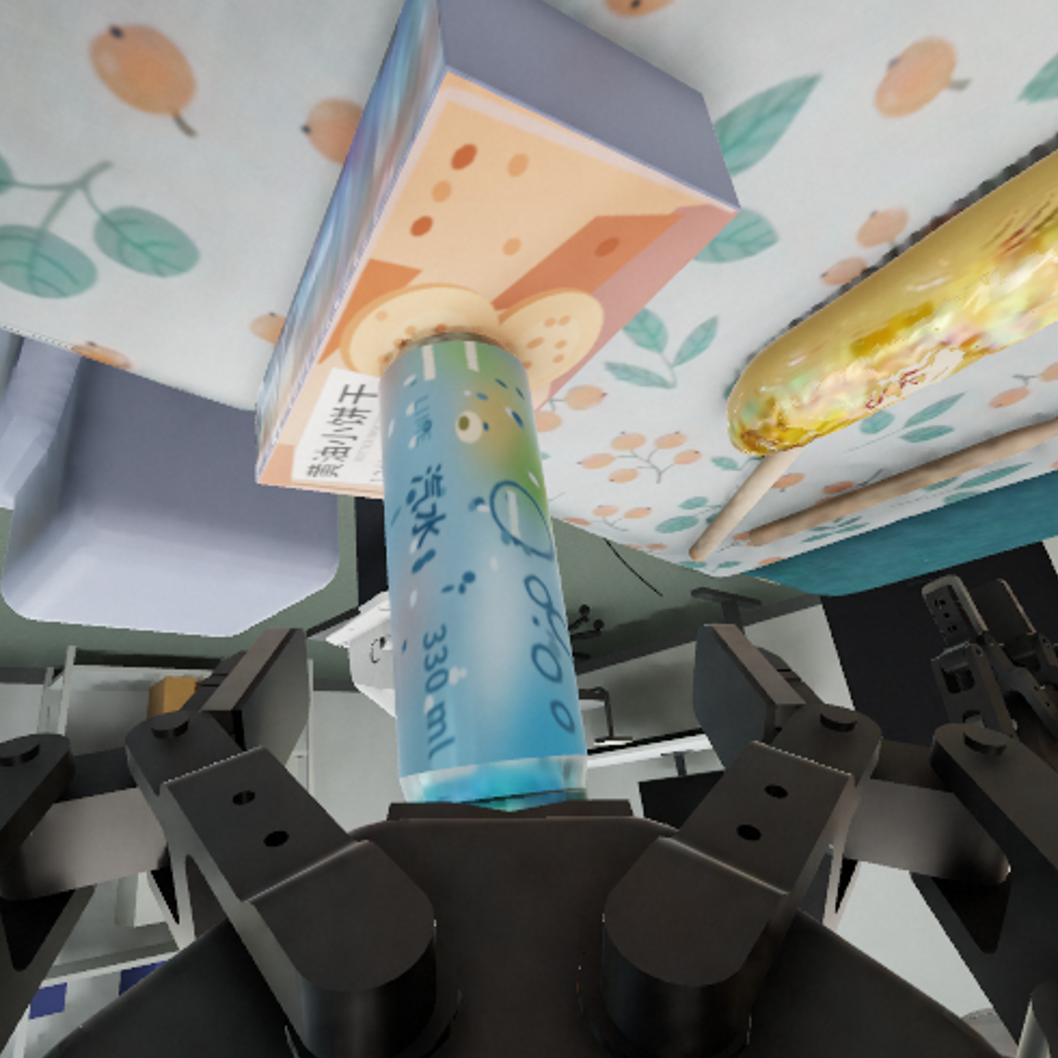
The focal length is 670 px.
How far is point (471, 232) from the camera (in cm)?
18.4
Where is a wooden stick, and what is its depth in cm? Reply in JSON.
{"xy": [735, 514], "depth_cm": 49.7}
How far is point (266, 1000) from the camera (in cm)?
5.9
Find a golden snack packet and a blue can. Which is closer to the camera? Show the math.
Golden snack packet: at (907, 318), depth ≈ 27.3 cm
Blue can: at (497, 579), depth ≈ 18.6 cm
Compare the depths: 18.6 < 27.3
Answer: blue can
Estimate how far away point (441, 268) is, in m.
0.195
